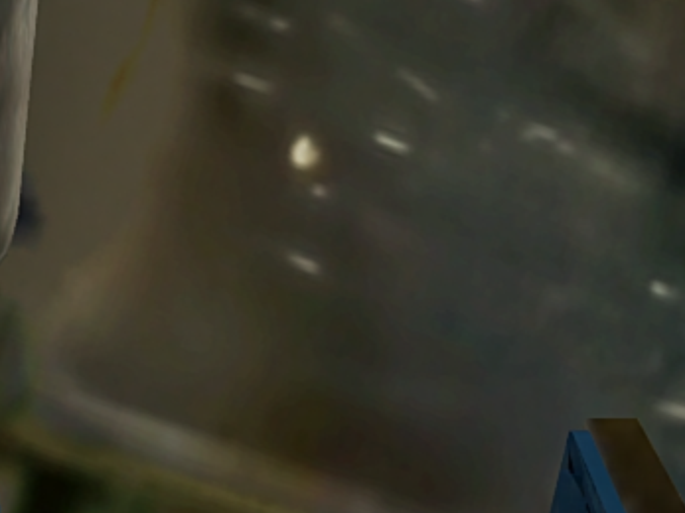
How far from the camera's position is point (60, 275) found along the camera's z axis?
0.276 m

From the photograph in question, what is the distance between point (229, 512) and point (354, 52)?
0.136m

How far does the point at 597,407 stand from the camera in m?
0.297

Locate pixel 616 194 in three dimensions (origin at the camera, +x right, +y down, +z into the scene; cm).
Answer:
(7.9, -1.8, 30.2)

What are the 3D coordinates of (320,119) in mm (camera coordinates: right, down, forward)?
(-7, -40, 290)

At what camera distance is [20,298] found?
10.81 inches

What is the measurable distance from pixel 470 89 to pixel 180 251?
0.097 metres

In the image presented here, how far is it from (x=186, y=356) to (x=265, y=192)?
52mm

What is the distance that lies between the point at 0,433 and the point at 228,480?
0.213 feet

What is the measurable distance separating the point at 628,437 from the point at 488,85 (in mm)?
197

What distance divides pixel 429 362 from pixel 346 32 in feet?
0.324

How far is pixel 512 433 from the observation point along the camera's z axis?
293 mm

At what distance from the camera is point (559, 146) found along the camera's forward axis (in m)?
0.300

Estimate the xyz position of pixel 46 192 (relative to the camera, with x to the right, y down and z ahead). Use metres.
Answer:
(-0.084, -0.018, 0.277)

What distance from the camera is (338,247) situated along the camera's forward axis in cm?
28.9

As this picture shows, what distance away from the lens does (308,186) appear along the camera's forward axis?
289 mm

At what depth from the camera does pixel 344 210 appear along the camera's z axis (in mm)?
290

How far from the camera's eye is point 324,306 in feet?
0.942
